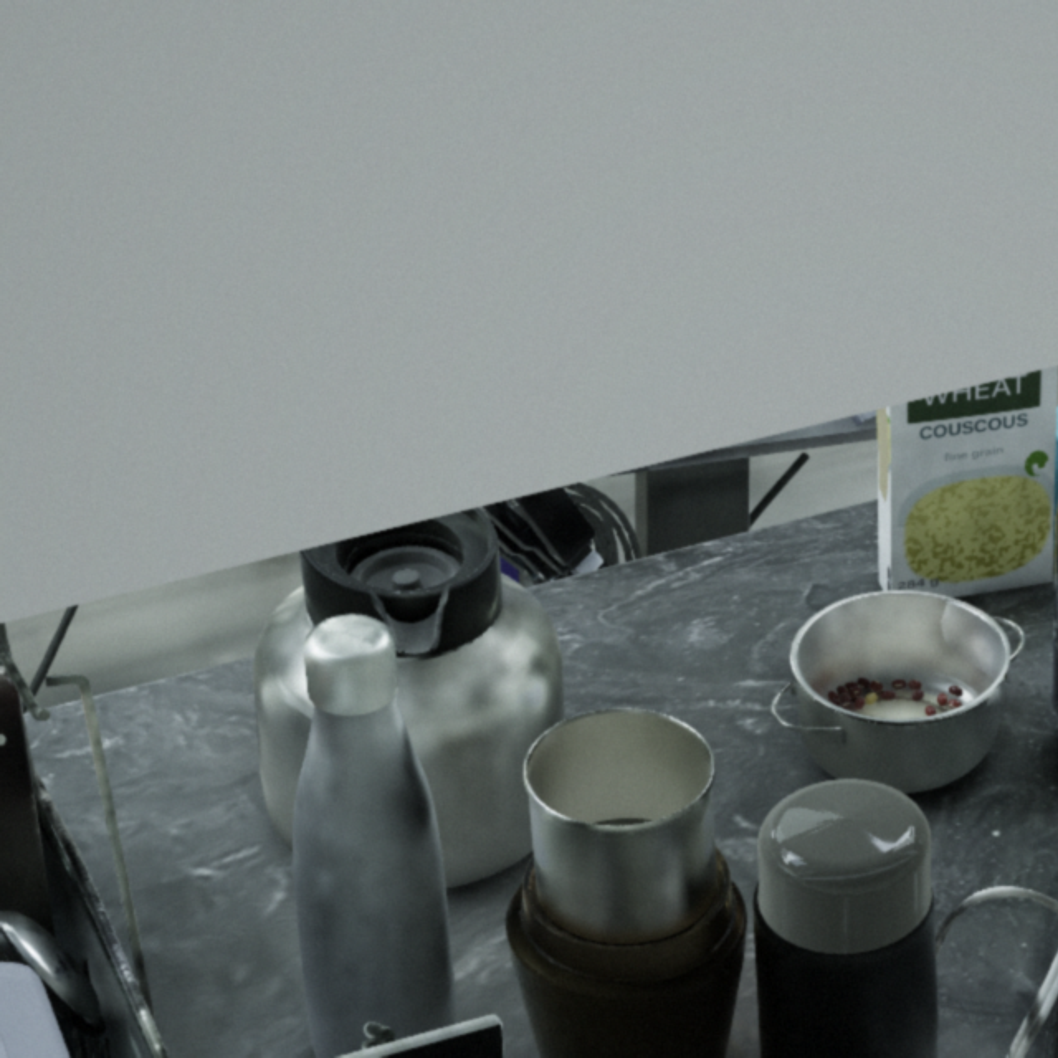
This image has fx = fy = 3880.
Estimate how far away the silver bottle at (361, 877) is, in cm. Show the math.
Actual span ≈ 7.0 cm
Opposite edges: (294, 884), (444, 869)
Apparent span = √((444 − 294)² + (884 − 869)²) = 151 px
Distance = focal length × actual span / apparent span = 3880 × 7.0 / 151 = 179.9 cm
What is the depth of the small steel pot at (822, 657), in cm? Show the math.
Actual span ≈ 11.7 cm
Opposite edges: (790, 655), (998, 720)
Apparent span = √((998 − 790)² + (720 − 655)²) = 218 px
Distance = focal length × actual span / apparent span = 3880 × 11.7 / 218 = 208.2 cm
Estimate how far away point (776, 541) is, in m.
2.268
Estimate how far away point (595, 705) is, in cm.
213.9
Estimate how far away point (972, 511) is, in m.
2.191
